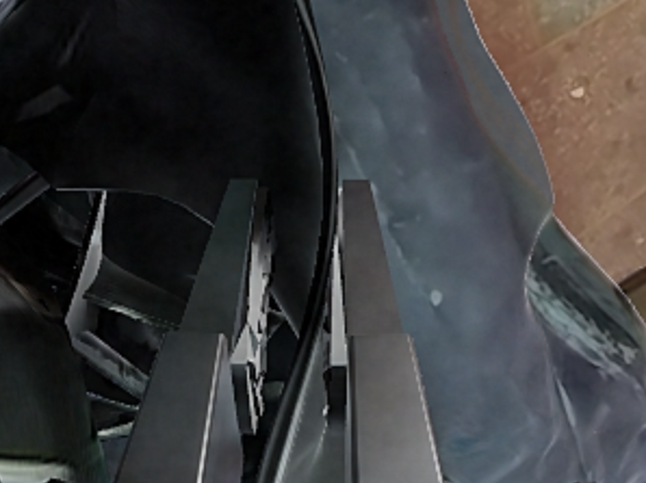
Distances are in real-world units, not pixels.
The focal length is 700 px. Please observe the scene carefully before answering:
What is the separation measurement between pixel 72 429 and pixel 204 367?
55 millimetres

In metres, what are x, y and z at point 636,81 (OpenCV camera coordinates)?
(0.628, -0.306, 1.285)

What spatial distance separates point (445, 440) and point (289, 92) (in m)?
0.29

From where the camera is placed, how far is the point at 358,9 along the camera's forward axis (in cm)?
24.5

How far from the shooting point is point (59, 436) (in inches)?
4.44

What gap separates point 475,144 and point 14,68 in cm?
20.7

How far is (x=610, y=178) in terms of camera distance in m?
1.38

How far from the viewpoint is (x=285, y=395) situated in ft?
0.34

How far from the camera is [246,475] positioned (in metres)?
0.26

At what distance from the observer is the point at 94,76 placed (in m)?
0.12

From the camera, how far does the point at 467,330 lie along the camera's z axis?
1.106 feet

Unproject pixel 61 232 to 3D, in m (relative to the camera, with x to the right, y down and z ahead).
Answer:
(-0.089, -0.001, 0.230)

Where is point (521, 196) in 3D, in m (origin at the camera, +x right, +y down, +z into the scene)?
(0.093, -0.020, 0.322)

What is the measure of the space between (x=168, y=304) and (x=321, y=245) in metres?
0.12

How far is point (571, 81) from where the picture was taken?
48.43 inches

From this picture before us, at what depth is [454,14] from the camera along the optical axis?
25.9 centimetres

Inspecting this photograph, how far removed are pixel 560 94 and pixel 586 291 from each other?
913 mm
